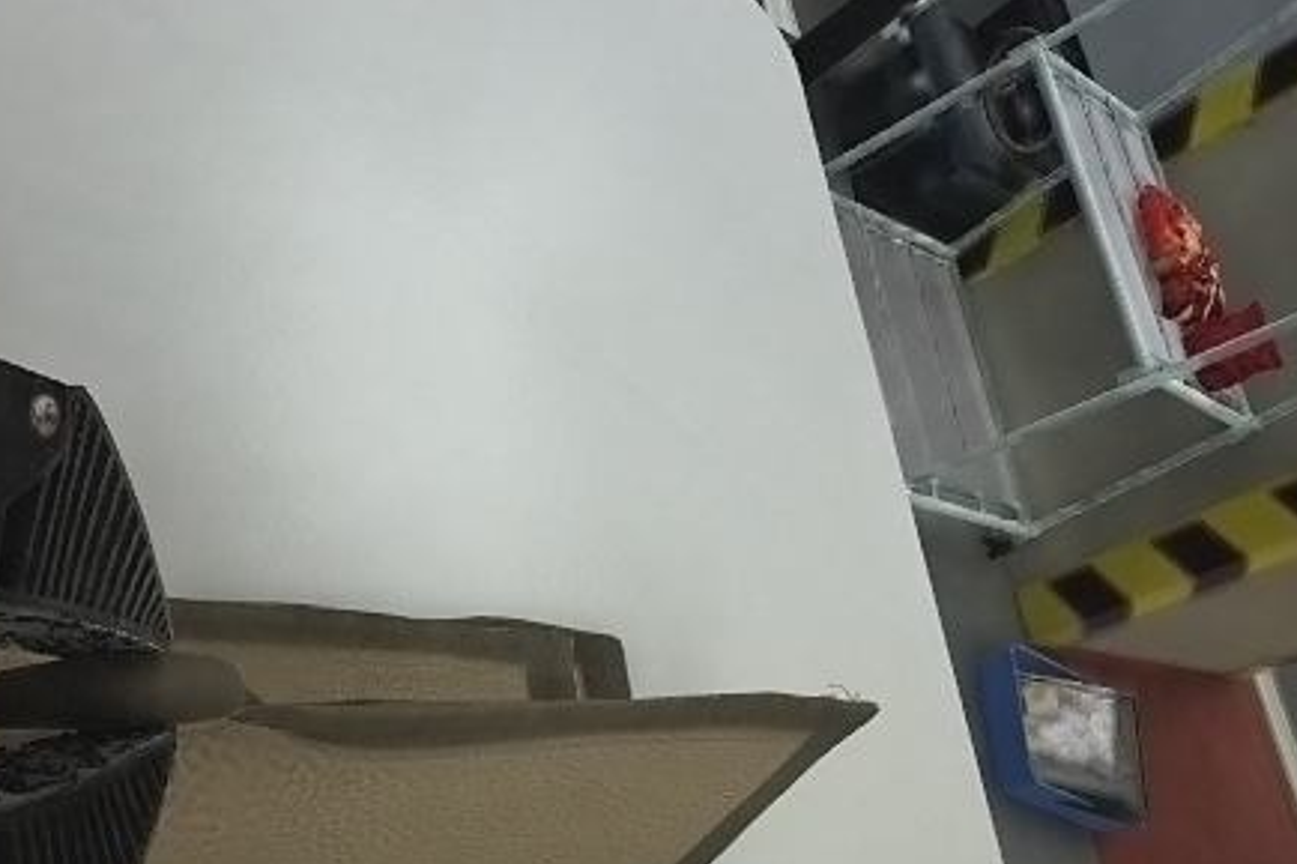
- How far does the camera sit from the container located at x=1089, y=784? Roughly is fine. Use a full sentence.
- From the look of it, the container located at x=1089, y=784 is 7 ft from the camera.
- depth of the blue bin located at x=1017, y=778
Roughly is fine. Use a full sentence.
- Seen from the camera, the blue bin located at x=1017, y=778 lies at a depth of 6 ft.
